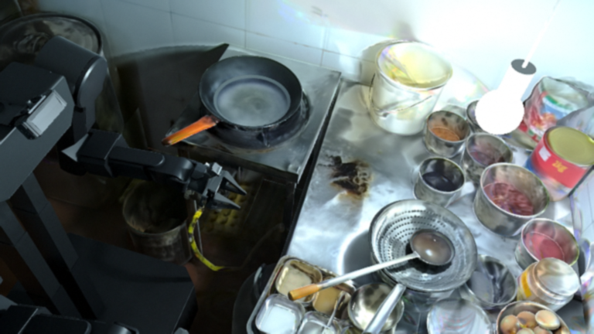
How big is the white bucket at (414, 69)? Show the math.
Real size ≈ 31.5 cm
Edge pixels: (380, 127), (425, 44)
Apparent size = √((425 - 380)² + (127 - 44)²) = 94 px
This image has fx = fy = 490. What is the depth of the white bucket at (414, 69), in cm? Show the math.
Depth = focal length · real size / apparent size = 490 · 31.5 / 94 = 164.2 cm
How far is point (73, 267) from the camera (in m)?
1.440
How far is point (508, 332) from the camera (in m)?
1.173
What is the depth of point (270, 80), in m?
1.637
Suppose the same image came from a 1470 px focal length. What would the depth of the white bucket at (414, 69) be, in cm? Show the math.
Depth = focal length · real size / apparent size = 1470 · 31.5 / 94 = 492.6 cm
